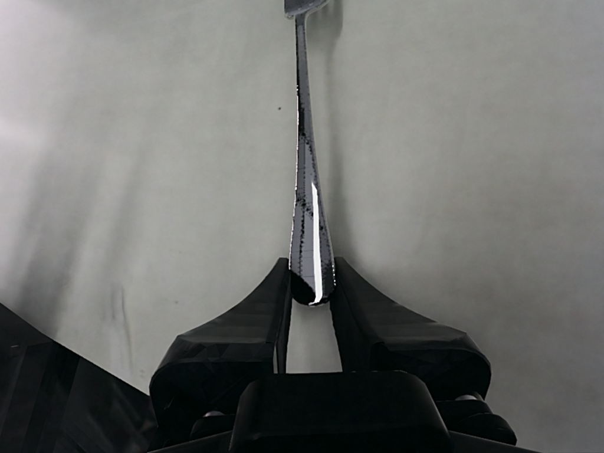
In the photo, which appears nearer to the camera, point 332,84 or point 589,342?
point 589,342

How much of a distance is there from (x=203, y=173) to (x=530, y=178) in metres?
0.169

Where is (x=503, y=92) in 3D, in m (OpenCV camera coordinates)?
(0.085, -0.057, 0.115)

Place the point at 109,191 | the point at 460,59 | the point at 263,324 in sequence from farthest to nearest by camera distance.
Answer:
the point at 109,191, the point at 460,59, the point at 263,324

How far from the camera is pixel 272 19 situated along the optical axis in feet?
0.567

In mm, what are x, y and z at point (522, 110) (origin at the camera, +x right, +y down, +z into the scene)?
(91, -48, 112)

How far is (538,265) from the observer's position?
0.335 ft

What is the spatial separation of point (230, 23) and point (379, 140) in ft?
0.462

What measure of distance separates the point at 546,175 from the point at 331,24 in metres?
0.132

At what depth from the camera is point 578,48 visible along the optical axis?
0.352 ft

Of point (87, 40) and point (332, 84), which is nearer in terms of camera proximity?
point (332, 84)

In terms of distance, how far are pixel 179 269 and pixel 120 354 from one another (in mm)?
74

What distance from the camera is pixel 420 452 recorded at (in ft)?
0.085

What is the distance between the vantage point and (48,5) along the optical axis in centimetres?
31.0

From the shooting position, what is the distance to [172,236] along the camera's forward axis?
0.587 feet

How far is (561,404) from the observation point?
0.094m

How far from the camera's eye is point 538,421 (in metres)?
0.096

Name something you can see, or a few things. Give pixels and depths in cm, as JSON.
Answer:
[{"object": "silver metal fork", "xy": [308, 289], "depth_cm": 10.3}]
